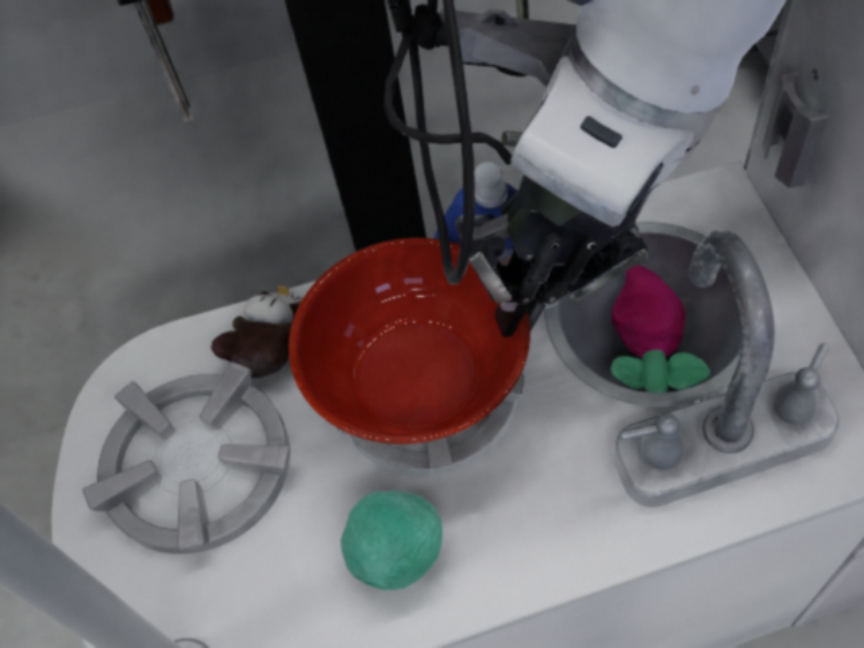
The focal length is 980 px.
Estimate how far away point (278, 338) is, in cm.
70.7
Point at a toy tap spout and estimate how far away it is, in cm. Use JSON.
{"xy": [717, 250], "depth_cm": 59.1}
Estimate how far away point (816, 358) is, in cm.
65.6
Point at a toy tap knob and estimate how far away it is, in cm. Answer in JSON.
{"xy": [664, 446], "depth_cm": 64.2}
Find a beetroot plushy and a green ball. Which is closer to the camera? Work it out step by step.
Beetroot plushy: at (645, 315), depth ≈ 77.0 cm
Green ball: at (396, 528), depth ≈ 60.4 cm
Compare the depths: 60.4 < 77.0
Answer: green ball
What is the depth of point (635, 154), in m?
0.483
